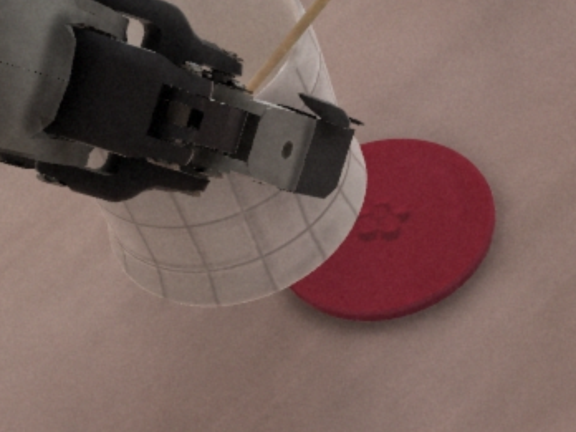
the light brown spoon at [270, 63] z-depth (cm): 30
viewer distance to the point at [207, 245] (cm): 31
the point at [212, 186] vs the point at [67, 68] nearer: point at [67, 68]
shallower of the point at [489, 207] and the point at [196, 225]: point at [196, 225]
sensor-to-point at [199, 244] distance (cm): 31
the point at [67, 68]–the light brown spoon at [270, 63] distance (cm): 9
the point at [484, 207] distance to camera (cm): 39
